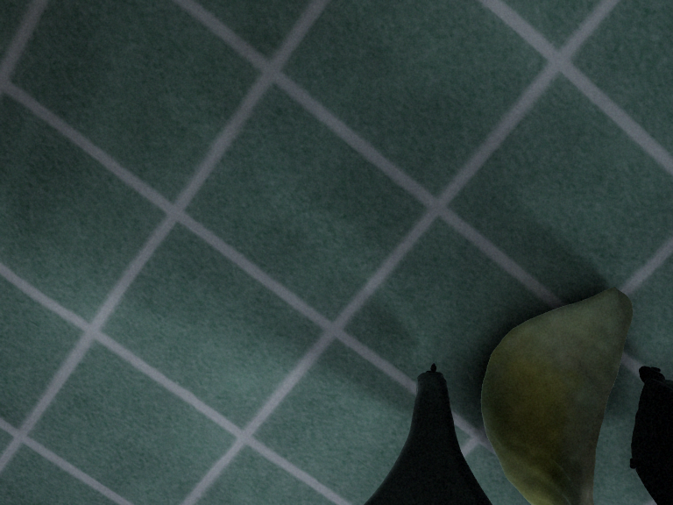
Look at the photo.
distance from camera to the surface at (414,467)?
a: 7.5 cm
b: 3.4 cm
a: 7.5 cm
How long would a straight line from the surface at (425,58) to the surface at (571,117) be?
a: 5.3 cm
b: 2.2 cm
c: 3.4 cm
c: 3.4 cm
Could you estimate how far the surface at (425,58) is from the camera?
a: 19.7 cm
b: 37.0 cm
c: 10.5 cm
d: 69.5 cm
c: 10.5 cm
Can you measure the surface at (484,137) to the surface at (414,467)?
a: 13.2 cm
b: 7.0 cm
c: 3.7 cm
b: 7.0 cm
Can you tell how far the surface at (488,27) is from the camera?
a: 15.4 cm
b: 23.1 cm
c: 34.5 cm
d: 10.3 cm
d: 10.3 cm
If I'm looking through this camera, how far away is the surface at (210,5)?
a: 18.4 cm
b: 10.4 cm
b: 10.4 cm
